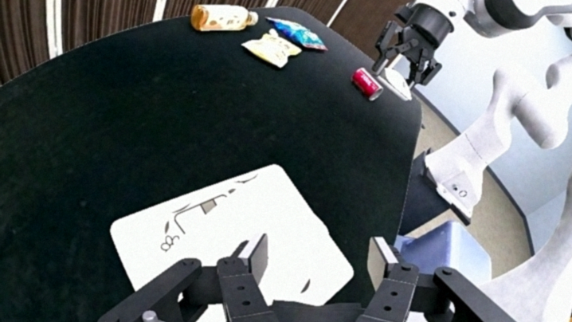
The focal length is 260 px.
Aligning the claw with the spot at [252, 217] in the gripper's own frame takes 7.1 centimeters to the left and 1.6 centimeters down.
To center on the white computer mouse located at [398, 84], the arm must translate right.
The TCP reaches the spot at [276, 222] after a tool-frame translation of 4.7 centimeters to the left, 2.4 centimeters down and 12.5 centimeters forward.
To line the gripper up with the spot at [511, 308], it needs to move 19.2 centimeters to the right.
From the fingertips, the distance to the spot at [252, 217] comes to 13.4 centimeters.
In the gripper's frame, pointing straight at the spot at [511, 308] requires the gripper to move down.
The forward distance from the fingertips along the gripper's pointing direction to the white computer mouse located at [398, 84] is 27.2 centimeters.
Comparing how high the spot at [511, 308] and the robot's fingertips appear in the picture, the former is lower.
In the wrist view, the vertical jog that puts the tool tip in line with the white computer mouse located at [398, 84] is 16.2 centimeters up.
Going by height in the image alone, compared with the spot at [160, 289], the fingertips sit higher.
